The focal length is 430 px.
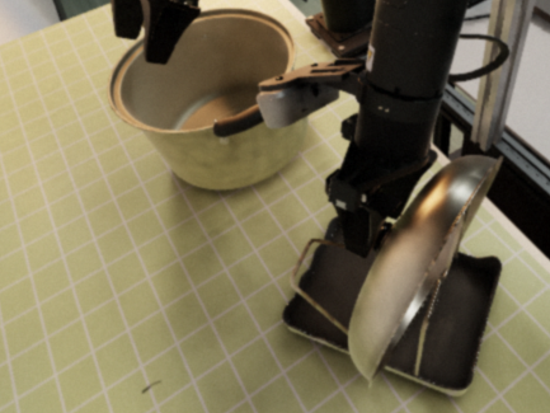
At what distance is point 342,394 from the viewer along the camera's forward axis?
411mm

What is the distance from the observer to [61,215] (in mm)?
651

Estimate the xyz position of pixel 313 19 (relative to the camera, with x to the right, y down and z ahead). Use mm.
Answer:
(83, -319, 726)

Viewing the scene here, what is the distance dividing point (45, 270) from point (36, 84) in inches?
15.17

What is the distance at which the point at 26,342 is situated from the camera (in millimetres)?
555

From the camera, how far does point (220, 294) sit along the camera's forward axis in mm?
513

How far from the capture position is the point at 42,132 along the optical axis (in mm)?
762

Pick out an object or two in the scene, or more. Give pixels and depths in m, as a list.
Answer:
- dark grey rack [438,352]: 0.397 m
- silver pot lid [395,290]: 0.254 m

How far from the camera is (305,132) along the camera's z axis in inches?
23.31

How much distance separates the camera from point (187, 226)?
1.904 feet

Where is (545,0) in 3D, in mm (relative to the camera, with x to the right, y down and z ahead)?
(468, -353, 623)

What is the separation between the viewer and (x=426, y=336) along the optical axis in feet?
1.343

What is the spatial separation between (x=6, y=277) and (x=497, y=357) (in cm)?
57.8
